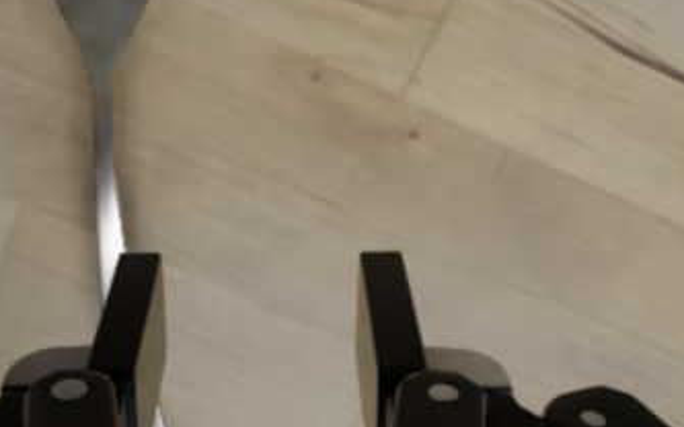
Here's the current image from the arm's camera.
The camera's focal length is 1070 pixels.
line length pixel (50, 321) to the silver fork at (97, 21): 8.7 cm
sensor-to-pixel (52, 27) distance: 26.0 cm
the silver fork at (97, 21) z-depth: 25.5 cm
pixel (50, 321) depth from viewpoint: 29.1 cm
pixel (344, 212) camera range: 28.4 cm
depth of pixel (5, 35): 26.1 cm
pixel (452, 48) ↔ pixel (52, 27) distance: 10.0 cm
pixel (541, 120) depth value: 27.8 cm
